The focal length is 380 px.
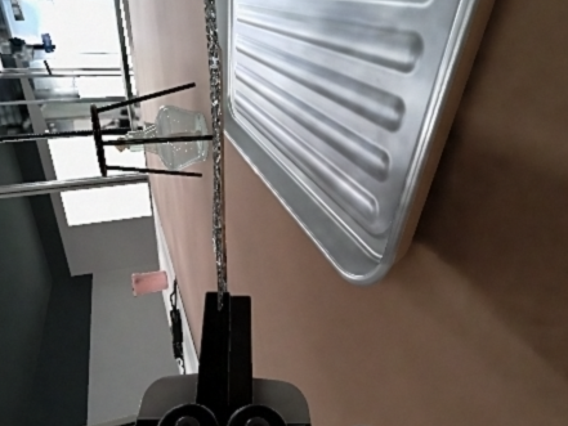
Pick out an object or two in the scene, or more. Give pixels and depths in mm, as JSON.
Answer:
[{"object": "black tripod", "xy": [123, 142], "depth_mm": 381}, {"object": "pink cylinder", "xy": [143, 282], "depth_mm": 1438}]

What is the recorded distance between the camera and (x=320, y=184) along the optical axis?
0.673 feet

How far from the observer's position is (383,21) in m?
0.15

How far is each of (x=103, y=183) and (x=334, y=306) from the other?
163.7cm

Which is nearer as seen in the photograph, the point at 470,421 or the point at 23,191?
the point at 470,421

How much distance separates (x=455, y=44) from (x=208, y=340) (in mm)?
96

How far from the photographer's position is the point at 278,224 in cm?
27.3

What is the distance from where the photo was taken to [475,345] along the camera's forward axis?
129 mm

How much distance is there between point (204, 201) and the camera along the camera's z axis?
52.1 centimetres

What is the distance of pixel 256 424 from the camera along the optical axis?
68 millimetres

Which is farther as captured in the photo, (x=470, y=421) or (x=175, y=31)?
(x=175, y=31)

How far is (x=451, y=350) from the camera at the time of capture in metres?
0.14

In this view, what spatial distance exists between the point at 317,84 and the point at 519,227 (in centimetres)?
11.6

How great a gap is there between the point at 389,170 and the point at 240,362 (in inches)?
3.89

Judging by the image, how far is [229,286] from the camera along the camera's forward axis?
17.39 inches

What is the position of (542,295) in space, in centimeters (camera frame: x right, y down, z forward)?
(6.7, 2.2, 10.8)

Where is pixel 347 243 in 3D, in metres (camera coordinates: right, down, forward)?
(0.028, 0.015, 0.181)

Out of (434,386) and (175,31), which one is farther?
(175,31)
